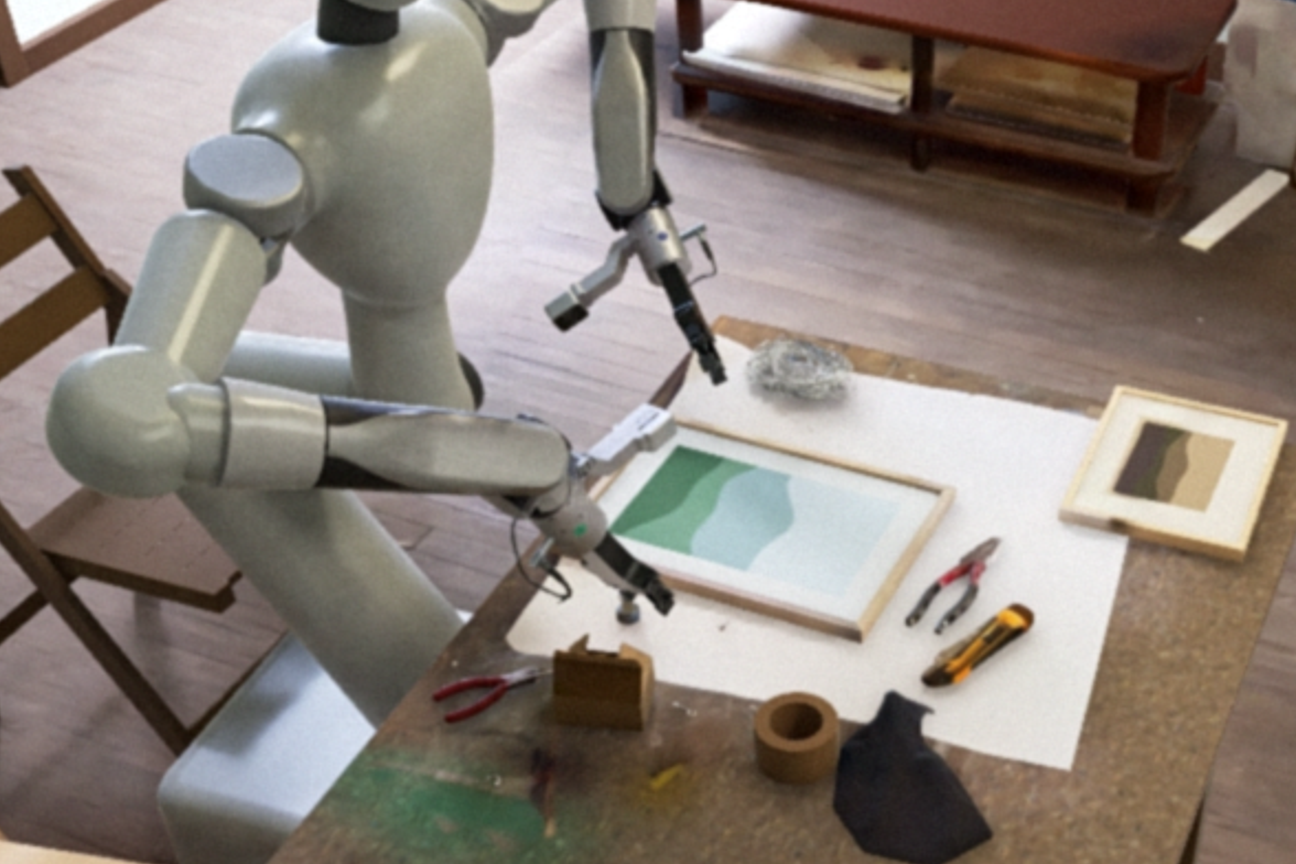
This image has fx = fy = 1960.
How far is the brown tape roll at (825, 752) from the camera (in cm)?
202.4
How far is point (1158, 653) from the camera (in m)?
2.09
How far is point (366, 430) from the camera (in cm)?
167.9
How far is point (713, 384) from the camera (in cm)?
244.6
